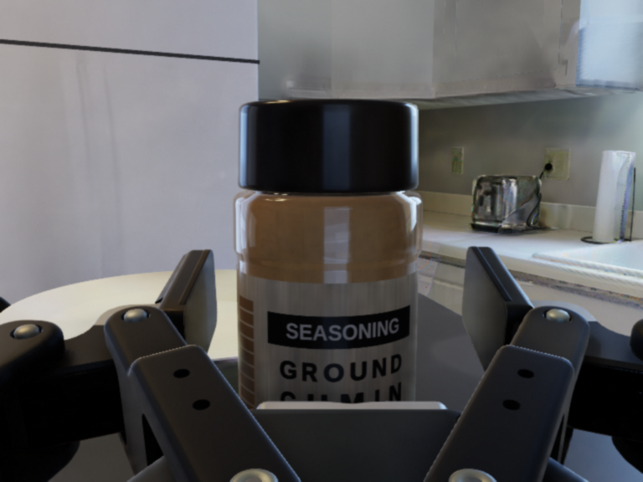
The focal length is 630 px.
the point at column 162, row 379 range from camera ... 9.3 cm
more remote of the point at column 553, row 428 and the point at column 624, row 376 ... the point at column 624, row 376
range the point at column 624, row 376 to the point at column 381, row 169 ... 6.0 cm
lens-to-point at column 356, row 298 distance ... 13.2 cm
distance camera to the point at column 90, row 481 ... 17.6 cm
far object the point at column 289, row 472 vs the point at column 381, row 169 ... the point at column 381, row 169
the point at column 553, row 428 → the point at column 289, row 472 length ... 3.6 cm
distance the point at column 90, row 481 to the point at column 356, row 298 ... 10.1 cm
